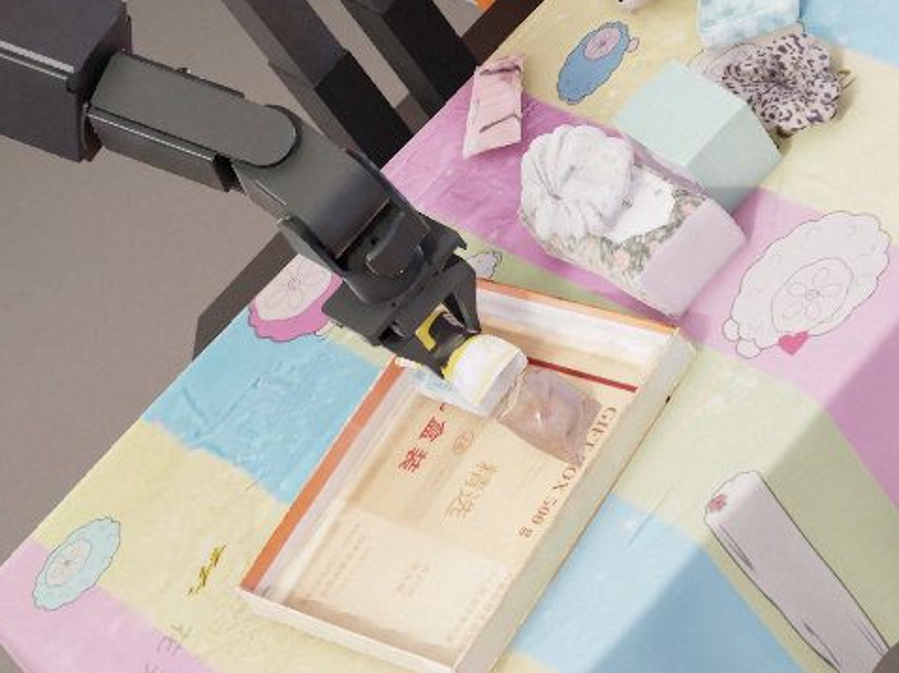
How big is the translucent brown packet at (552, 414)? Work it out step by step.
Physical span ≈ 6.3 cm
Endpoints: (511, 391), (587, 434)
Apparent span = √((587 − 511)² + (434 − 391)²) = 87 px
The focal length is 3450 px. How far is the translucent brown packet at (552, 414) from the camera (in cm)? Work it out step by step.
Depth = focal length × physical span ÷ apparent span = 3450 × 6.3 ÷ 87 = 249.8 cm
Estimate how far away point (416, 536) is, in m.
2.522
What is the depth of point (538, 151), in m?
2.570
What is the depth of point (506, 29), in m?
3.689
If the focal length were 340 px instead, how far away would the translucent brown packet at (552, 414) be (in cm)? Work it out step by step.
Depth = focal length × physical span ÷ apparent span = 340 × 6.3 ÷ 87 = 24.6 cm
